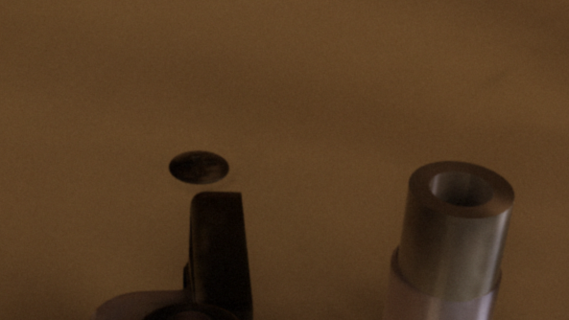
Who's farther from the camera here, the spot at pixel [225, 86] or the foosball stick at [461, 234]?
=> spot at pixel [225, 86]
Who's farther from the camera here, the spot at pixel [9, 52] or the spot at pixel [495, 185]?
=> spot at pixel [9, 52]
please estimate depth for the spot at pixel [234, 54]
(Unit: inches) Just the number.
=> 11.8
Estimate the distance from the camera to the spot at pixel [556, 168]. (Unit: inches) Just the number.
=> 10.3
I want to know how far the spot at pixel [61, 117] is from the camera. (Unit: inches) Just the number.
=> 10.5
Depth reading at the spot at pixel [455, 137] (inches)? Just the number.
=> 10.7
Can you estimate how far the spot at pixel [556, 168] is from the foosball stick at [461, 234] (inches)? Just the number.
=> 4.5
